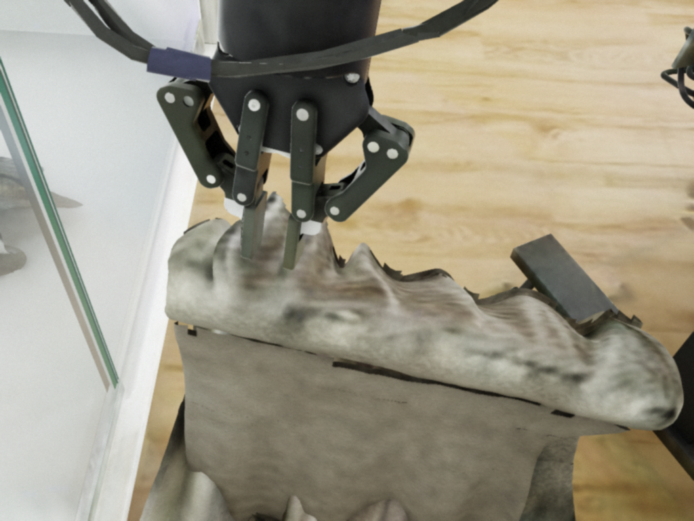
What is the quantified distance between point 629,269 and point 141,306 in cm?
75.4

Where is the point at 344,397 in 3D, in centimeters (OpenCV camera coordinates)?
(-0.2, 9.4, 49.3)

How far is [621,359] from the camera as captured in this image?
42.0cm

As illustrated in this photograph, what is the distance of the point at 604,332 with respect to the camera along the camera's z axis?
0.453m

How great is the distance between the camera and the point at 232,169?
395mm

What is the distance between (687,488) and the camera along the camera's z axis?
0.919 metres

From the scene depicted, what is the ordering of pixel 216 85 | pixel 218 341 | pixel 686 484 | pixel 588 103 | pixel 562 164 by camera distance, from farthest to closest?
pixel 588 103 → pixel 562 164 → pixel 686 484 → pixel 218 341 → pixel 216 85

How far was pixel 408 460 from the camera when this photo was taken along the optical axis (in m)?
0.540

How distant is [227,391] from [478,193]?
81.0 centimetres

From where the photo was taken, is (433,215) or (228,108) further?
(433,215)

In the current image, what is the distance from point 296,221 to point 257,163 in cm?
4.0

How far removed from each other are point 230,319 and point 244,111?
0.419 ft

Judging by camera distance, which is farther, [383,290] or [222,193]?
[222,193]

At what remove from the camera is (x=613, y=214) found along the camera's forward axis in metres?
1.218

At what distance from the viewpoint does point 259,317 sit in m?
0.421

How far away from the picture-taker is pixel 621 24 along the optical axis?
62.56 inches

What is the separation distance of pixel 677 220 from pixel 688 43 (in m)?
0.731

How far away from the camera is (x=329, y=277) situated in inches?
17.69

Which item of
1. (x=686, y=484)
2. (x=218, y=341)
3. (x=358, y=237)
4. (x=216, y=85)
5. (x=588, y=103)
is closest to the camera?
(x=216, y=85)

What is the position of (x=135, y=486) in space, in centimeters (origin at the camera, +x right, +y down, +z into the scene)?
(-25.8, 27.5, 87.7)

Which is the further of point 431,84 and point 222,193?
point 431,84

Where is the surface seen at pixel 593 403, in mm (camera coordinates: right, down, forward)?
(138, 80, 404)

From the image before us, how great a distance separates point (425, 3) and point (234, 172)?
4.361 ft
